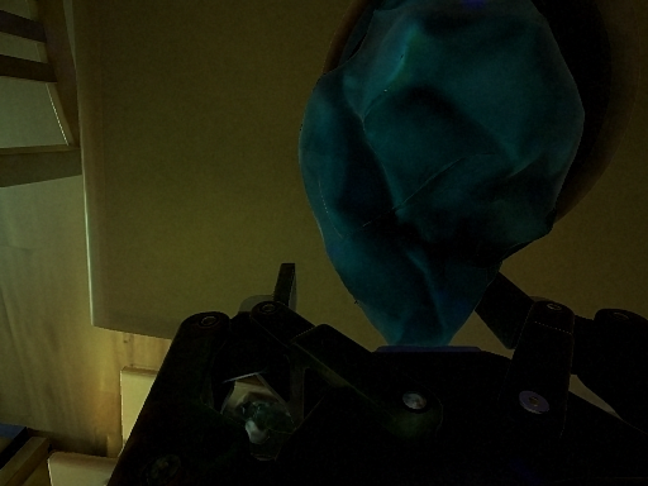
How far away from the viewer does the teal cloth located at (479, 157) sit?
approximately 3.2 in
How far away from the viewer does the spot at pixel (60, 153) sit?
approximately 15.8 in
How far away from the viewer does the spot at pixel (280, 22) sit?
approximately 8.3 in
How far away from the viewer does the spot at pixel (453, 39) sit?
approximately 2.7 in
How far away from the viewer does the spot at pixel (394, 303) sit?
approximately 5.0 in
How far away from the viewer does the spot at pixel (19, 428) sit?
approximately 52.0 in
